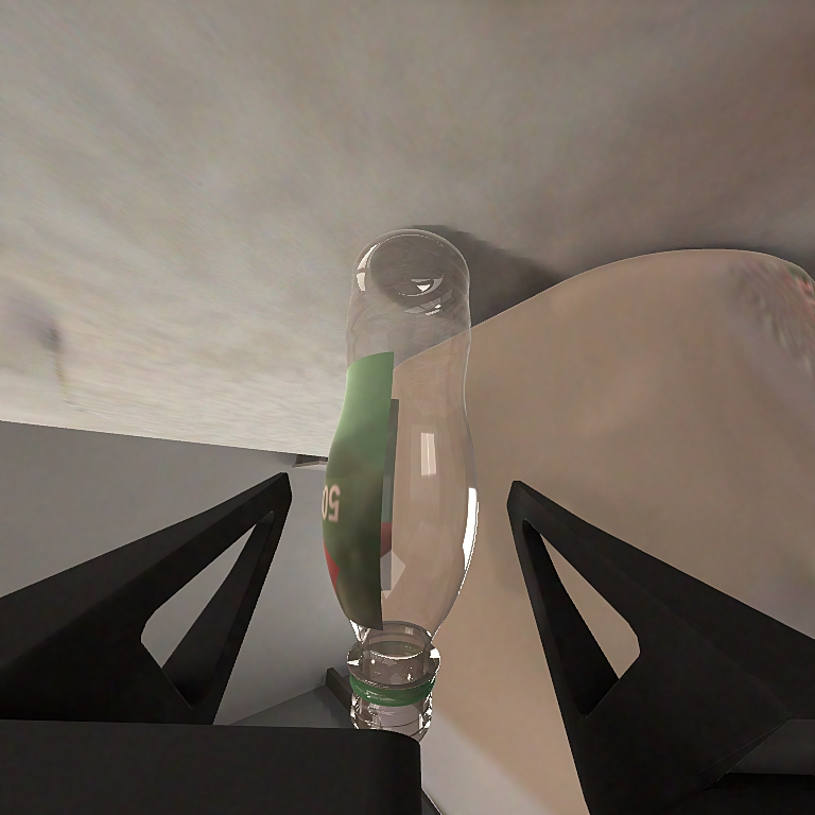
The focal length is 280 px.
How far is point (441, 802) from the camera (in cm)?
14.1
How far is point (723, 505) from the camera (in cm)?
9.3
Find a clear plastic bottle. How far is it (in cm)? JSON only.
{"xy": [394, 562], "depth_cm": 8.3}
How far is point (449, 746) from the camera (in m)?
0.136
